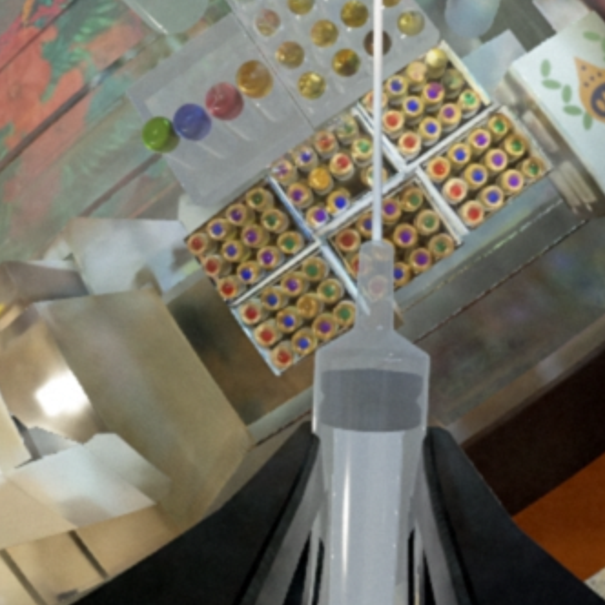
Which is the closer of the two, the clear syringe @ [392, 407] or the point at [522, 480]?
clear syringe @ [392, 407]
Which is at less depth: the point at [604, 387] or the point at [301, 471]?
point at [301, 471]
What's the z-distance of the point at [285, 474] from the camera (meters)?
0.074
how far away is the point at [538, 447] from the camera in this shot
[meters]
0.185
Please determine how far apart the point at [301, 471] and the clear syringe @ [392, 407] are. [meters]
0.017
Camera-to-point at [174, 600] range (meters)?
0.046
